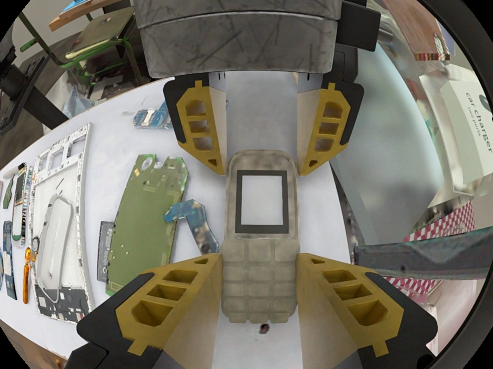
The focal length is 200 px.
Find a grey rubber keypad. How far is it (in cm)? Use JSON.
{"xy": [272, 279], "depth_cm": 9.0}
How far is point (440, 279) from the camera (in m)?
0.056
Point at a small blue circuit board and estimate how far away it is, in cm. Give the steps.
Location: (198, 218)
Opposite edges: (175, 204), (219, 245)
Size in the image = sqrt((219 - 175)^2 + (245 - 204)^2) = 60 px
Physical size ≈ 4.1 cm
Distance from the camera = focal length * physical size / size in the image = 200 * 4.1 / 60 = 13.7 cm
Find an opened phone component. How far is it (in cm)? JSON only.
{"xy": [24, 175], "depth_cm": 15.1}
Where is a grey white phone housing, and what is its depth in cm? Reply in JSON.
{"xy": [54, 197], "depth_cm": 14.0}
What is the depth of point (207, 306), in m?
0.062
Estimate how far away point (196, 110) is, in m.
0.115
